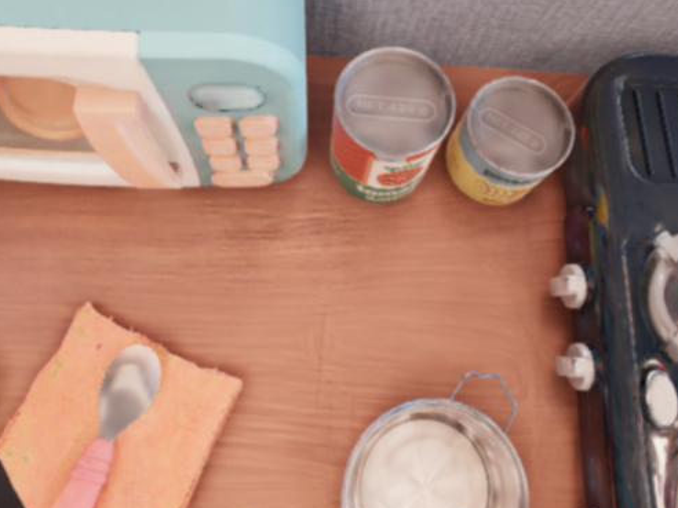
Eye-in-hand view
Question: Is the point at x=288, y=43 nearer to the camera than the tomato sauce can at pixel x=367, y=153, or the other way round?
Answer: The point at x=288, y=43.

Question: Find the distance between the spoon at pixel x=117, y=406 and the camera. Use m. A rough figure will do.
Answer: 0.33 m.

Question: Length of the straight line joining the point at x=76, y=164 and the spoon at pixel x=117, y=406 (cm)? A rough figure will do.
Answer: 14 cm.

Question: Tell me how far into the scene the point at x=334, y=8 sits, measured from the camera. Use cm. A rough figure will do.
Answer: 35 cm.

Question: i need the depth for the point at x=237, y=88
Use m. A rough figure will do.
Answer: 0.24 m.

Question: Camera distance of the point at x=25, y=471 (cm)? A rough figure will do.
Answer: 32 cm.

